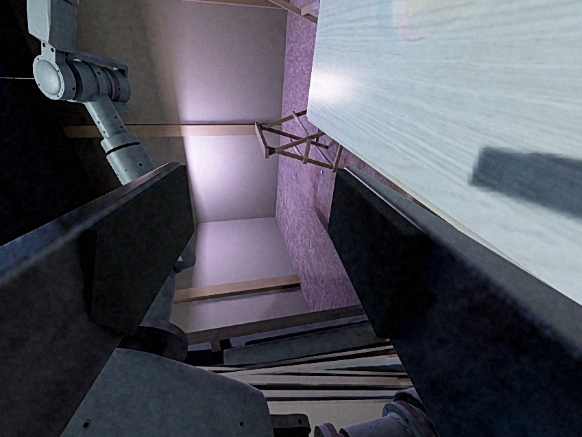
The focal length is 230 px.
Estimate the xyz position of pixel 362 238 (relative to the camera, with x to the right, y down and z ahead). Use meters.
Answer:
(0.019, 0.005, 0.066)

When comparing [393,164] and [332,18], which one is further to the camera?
[332,18]

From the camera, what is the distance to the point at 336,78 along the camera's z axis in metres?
0.41

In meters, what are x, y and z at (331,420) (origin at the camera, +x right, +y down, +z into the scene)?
(0.170, 0.907, 1.069)

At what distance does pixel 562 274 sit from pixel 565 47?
0.454 ft

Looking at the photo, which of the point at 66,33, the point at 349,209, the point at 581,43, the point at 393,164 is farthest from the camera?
the point at 66,33

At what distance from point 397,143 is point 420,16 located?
122mm

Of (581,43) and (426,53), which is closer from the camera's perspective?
(581,43)

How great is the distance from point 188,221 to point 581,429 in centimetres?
9.3

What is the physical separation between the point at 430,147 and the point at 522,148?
2.98 inches

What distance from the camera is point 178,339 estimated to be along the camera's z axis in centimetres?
35.6

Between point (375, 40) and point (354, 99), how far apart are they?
2.95 inches

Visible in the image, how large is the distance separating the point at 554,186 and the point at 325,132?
37.0 cm

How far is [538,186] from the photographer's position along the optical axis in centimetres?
17.0

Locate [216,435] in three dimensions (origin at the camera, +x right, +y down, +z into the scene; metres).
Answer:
(-0.093, 0.265, 0.278)

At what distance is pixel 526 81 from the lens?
0.559 feet

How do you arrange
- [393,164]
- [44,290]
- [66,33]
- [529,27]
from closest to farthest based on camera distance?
1. [44,290]
2. [529,27]
3. [393,164]
4. [66,33]

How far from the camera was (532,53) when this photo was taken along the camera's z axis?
16.6 cm

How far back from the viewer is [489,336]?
33 millimetres

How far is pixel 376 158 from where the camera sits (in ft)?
1.08

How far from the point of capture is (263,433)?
1.044 ft

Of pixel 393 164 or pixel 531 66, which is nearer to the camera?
pixel 531 66

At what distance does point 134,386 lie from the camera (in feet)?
0.84
